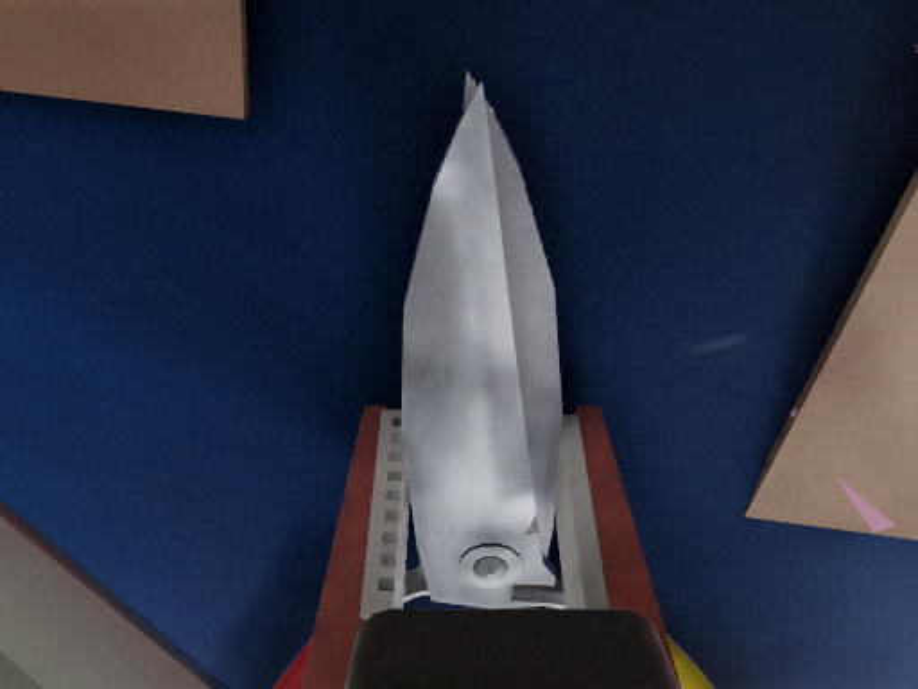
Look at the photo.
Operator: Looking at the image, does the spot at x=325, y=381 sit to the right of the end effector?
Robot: No.
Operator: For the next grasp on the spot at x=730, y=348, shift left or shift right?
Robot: Right.
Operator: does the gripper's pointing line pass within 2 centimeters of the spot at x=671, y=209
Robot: No.
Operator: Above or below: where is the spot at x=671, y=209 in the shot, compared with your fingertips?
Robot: Above.
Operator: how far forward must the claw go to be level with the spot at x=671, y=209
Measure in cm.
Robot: 0.6 centimeters.
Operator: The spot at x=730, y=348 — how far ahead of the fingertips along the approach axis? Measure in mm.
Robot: 6 millimeters.
